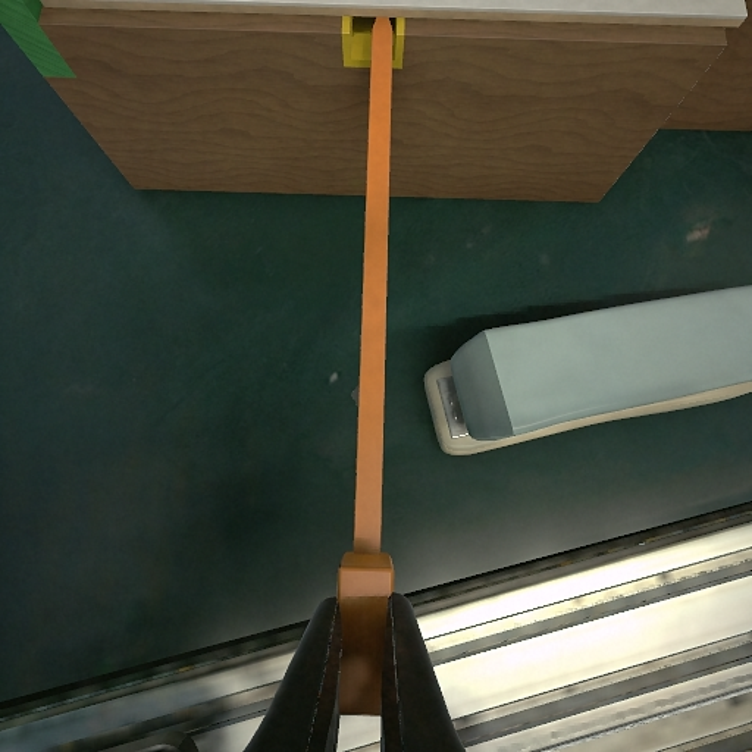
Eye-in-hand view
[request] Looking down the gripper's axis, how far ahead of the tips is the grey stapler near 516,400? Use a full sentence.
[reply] The approach-axis offset between the TCP and the grey stapler near 516,400 is 5.9 centimeters.
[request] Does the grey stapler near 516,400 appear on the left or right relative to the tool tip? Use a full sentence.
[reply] The side of the gripper that the grey stapler near 516,400 is on is the right.
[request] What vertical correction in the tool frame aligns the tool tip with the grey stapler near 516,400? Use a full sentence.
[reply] From the hand camera's perspective, the grey stapler near 516,400 is offset from the gripper centerline by 2.3 centimeters up.
